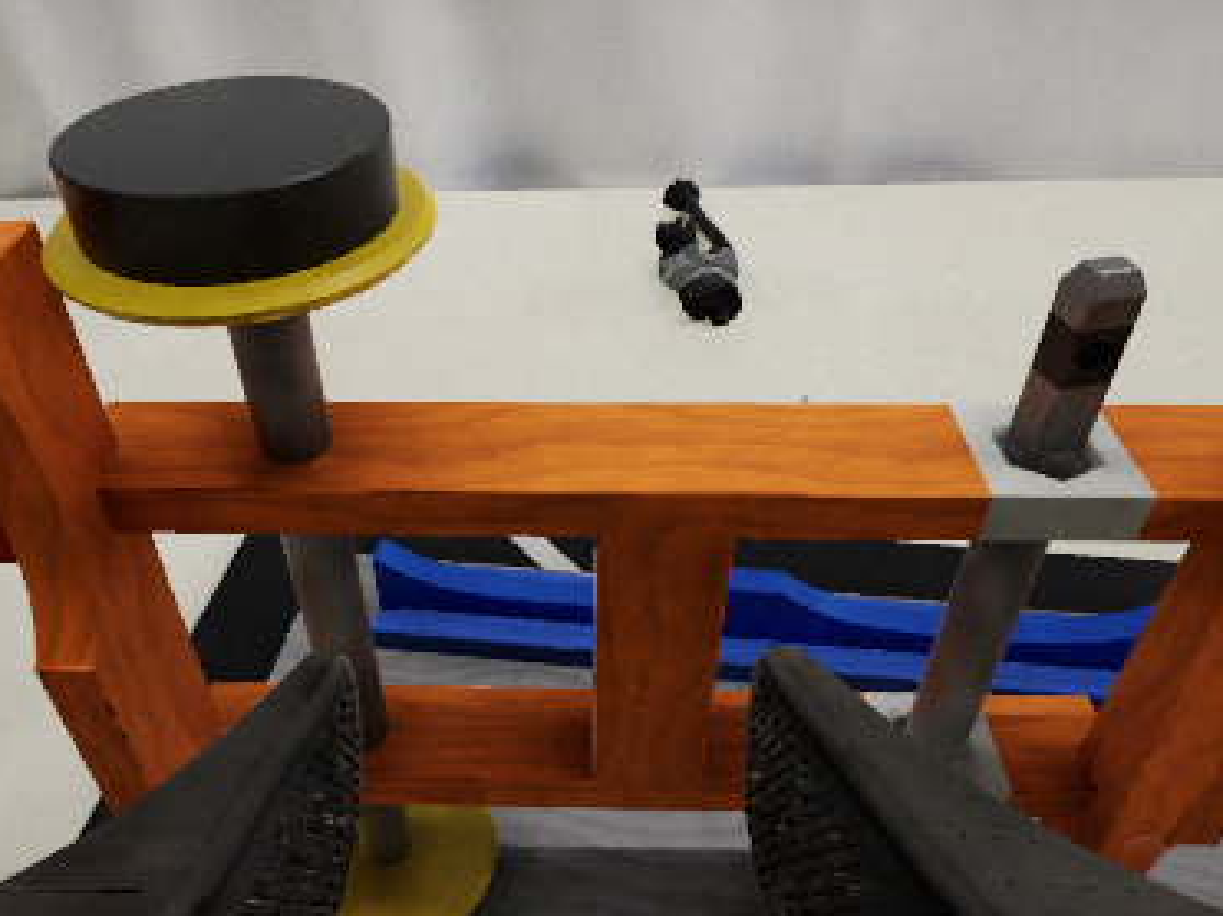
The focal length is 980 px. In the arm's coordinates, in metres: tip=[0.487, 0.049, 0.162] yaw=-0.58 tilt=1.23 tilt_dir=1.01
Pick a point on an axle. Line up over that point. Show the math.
Axle: pixel (1096, 285)
Where the gripper would land: below the image
Error right in the image ≈ 0.063 m
Error up in the image ≈ 0.026 m
Image right, in the arm's axes = (cos(yaw), sin(yaw)) = (cos(-0.58), sin(-0.58)) = (0.836, -0.548)
Image up, in the arm's axes = (-sin(yaw), cos(yaw)) = (0.548, 0.836)
Move = error right × image right + error up × image up = 0.063 × (0.836, -0.548) + 0.026 × (0.548, 0.836) = (0.067, -0.013) m
Goal = tip + move = (0.487, 0.049) + (0.067, -0.013) = (0.554, 0.036) m
Length of the move = √(0.067² + (-0.013)²) = 0.068 m
Already lined up (within 0.02 m)? 0.068 ≥ 0.02, so no
